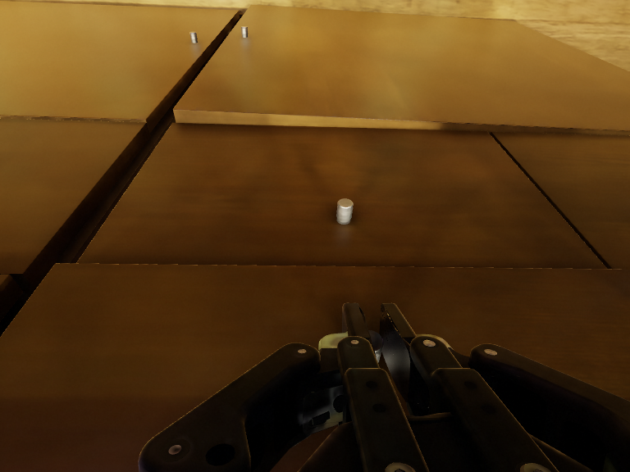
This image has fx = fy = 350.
In camera coordinates, the cabinet door at x=59, y=41 has a depth of 619 mm.
The distance separating point x=508, y=369 and the cabinet door at x=59, y=41 is roughly 813 mm.
From where the picture was taken, point x=289, y=410 is about 113 mm away.
